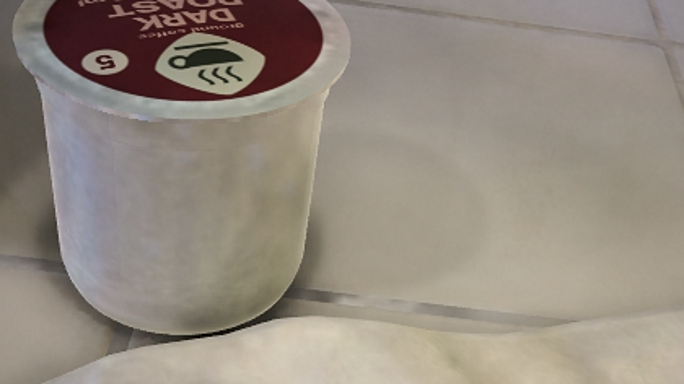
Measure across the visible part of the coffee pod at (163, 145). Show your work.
True size ≈ 4.2 cm
Edge pixels: (50, 171), (322, 109)
Size in the image = √((322 − 50)² + (171 − 109)²) = 279 px
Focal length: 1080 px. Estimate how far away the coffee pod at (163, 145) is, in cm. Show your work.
Distance = focal length × true size ÷ size in the image = 1080 × 4.2 ÷ 279 = 16.3 cm
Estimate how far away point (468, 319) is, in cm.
18.8
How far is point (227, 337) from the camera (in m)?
0.16
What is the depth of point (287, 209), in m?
0.17
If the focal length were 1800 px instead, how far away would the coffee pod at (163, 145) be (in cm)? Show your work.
Distance = focal length × true size ÷ size in the image = 1800 × 4.2 ÷ 279 = 27.1 cm
